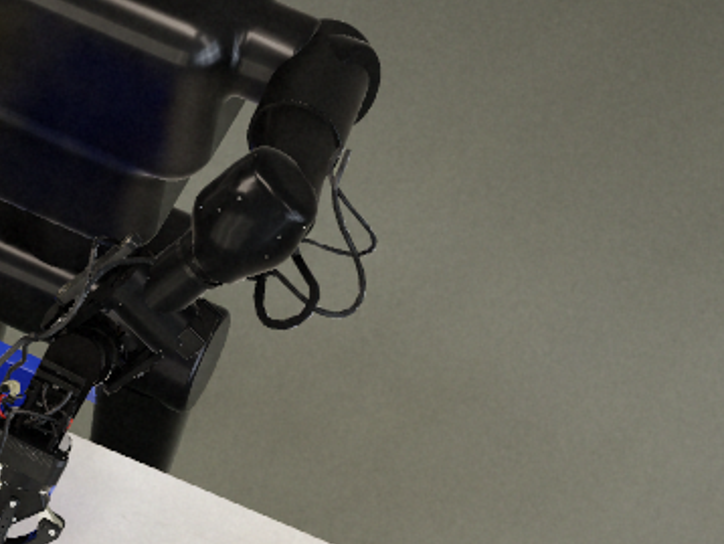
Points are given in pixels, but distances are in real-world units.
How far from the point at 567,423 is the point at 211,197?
1598mm

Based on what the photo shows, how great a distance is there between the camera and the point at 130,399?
12.497 feet

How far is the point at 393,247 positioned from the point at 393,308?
0.102m

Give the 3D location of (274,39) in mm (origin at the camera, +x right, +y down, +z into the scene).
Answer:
(-83, -220, 3331)

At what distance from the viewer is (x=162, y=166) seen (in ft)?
11.243

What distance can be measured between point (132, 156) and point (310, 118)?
0.263 m

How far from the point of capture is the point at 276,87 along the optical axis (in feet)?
10.761

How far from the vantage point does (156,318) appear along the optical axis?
126.40 inches

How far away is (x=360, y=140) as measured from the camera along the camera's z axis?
16.064 ft

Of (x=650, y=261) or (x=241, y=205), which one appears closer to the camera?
(x=241, y=205)

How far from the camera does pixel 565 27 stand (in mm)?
5080

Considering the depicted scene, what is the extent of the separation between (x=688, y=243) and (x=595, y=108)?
257 mm

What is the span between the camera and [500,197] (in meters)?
4.875

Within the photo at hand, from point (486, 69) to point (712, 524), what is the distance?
0.788 m

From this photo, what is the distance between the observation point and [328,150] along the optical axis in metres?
3.240

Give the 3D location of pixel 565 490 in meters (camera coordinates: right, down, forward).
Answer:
(0.264, 0.284, 4.601)

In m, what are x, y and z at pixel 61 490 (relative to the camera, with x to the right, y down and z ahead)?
(-0.309, 0.225, 3.612)

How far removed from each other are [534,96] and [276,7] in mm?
1671

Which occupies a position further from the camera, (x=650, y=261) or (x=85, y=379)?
(x=650, y=261)

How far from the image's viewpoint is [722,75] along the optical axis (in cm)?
507.1
